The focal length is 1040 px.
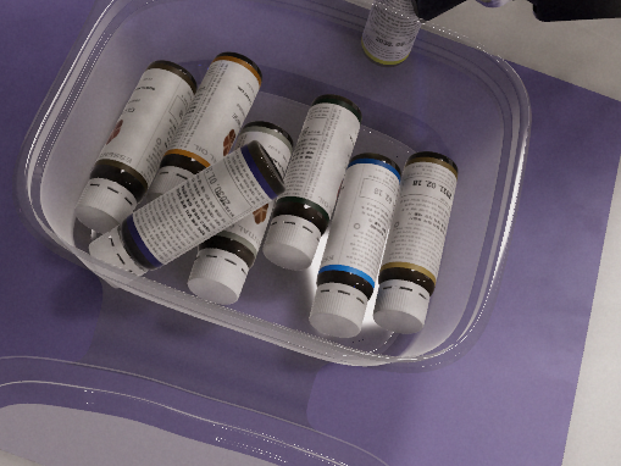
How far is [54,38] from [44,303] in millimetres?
130

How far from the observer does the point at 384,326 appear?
1.400ft

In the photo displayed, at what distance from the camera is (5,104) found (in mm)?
455

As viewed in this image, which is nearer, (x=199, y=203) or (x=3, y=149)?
(x=199, y=203)

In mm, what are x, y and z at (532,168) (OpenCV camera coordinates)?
(103, -30, 484)

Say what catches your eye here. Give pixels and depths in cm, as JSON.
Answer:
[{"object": "small bottle", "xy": [315, 159], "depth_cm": 43.7}]

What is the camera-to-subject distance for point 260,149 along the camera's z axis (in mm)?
398

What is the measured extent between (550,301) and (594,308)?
0.071 ft

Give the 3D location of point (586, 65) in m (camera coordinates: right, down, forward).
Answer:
(0.139, -0.084, 0.523)

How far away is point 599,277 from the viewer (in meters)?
0.466

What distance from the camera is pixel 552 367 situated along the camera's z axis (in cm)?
43.9

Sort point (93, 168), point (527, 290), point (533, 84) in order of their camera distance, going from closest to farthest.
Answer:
point (93, 168), point (527, 290), point (533, 84)

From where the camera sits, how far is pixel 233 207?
39.8 cm

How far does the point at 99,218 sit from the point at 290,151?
8.6 cm

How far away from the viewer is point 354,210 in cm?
42.9

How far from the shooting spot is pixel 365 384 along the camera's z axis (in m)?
0.422

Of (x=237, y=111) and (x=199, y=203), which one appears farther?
(x=237, y=111)

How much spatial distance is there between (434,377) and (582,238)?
10.1cm
